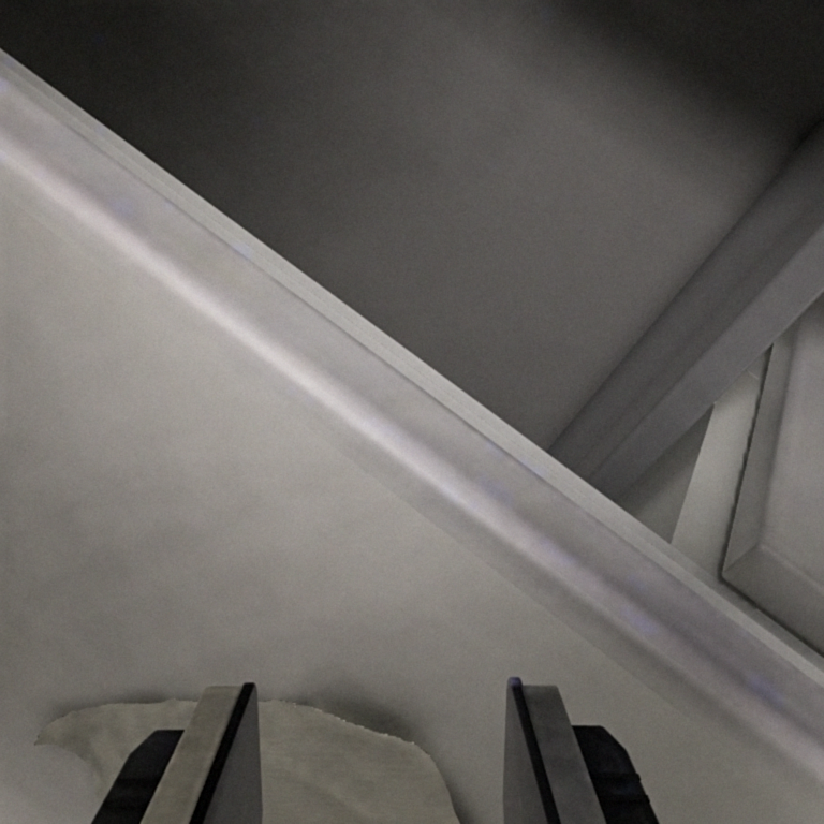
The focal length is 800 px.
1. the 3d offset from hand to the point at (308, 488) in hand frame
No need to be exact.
I'd say 2 cm to the left, 1 cm up and 10 cm forward.
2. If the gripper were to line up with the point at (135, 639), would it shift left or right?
Pretty sure it's left.
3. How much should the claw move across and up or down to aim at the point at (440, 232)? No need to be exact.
Jog 2 cm to the right and 8 cm up.
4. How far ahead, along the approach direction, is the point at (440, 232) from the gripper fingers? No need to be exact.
Looks like 28 cm.
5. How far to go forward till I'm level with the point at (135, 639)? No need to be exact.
I'd say 16 cm.
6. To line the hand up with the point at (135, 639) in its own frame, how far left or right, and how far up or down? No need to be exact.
Aligning the claw with the point at (135, 639) in the end effector's frame takes 9 cm to the left and 6 cm down.
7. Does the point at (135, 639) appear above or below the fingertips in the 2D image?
In the 2D image, the point at (135, 639) is above the fingertips.
